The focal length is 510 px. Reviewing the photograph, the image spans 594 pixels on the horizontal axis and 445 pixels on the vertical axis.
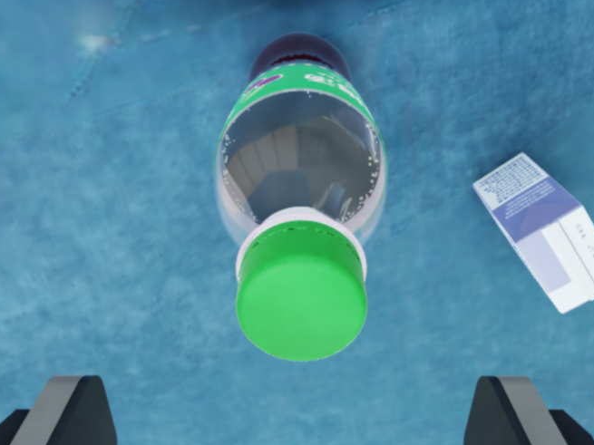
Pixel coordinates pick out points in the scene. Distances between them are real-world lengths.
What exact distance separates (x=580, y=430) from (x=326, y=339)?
54 millimetres

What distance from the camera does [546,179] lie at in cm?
30.7

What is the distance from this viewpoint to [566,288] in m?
0.30

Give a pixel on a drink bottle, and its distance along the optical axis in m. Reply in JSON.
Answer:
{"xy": [269, 165], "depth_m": 0.147}

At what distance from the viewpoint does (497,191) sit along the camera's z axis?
12.99 inches

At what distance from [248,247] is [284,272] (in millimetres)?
19

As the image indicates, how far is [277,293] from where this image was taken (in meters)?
0.11

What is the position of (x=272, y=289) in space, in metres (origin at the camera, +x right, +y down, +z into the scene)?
(-0.005, 0.015, 0.109)

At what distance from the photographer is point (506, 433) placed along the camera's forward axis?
0.07 m

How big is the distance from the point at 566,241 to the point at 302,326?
0.728 feet

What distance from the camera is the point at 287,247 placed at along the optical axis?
0.11 metres

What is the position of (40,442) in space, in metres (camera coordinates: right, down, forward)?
(-0.036, 0.031, 0.070)

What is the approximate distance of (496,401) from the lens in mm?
78

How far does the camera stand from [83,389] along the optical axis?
7.9 cm

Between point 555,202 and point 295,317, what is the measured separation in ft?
0.75
